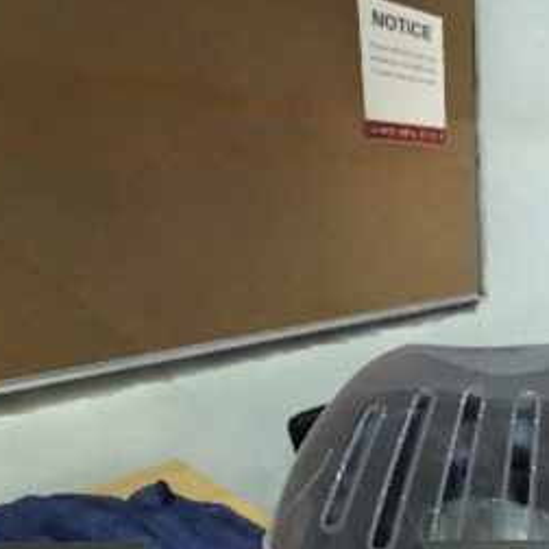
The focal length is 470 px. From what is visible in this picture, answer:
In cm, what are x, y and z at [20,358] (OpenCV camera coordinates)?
(-38.0, 13.2, 70.4)

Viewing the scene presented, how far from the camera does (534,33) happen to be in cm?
154.5

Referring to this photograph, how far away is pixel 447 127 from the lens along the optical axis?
50.87 inches

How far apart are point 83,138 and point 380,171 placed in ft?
2.104

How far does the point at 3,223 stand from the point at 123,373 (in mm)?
282

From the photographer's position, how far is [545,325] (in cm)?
158.6

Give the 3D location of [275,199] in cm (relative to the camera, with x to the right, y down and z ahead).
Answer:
(0.3, -13.2, 98.3)

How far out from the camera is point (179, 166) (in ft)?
2.872

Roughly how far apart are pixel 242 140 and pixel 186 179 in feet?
0.469

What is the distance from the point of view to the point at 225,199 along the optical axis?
0.920m

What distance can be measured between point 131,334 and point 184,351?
9.6 cm

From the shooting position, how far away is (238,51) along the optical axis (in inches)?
37.76

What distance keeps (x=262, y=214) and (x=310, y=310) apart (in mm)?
219

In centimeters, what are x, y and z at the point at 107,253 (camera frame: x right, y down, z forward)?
(-26.8, -2.2, 79.2)

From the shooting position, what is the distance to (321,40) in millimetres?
1071

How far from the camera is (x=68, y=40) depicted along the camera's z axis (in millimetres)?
795

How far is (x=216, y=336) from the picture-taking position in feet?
2.910
